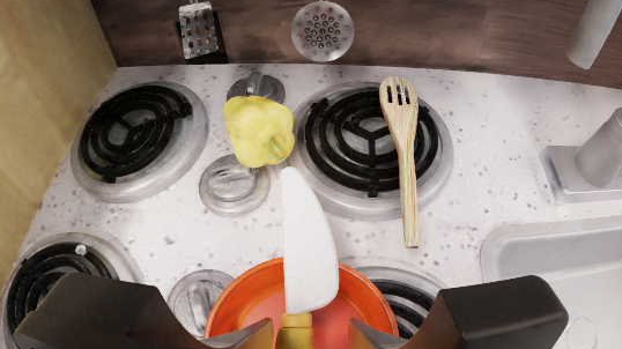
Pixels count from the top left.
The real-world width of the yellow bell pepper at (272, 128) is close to 4.9 cm.
